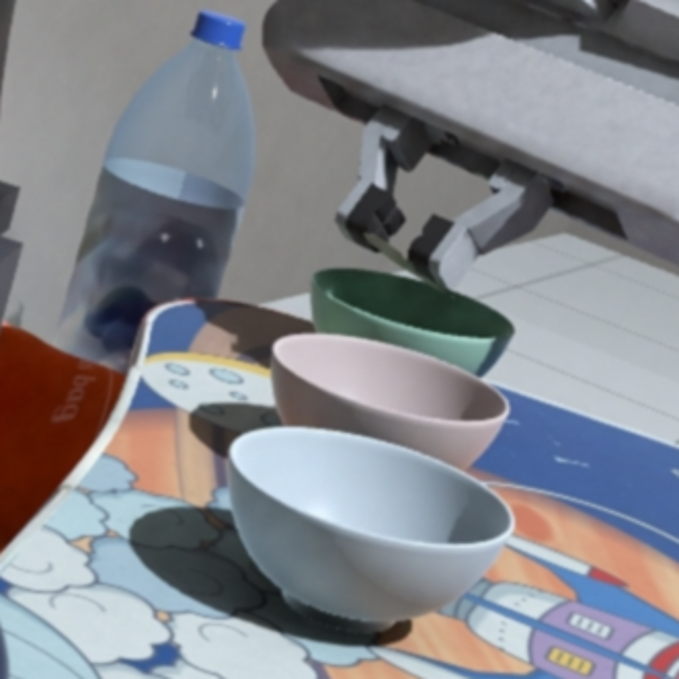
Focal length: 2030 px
Question: How far is it from the bowl at <357, 503> over to the spot at pixel <52, 115>?
Answer: 91.9 cm

Question: Which is closer to where the photo was taken from, the bowl at <357, 503> or the spot at pixel <52, 115>?
Answer: the bowl at <357, 503>

Question: Give me the direct distance from the spot at pixel <452, 513> to the spot at pixel <91, 308>.
Answer: 74.2 cm

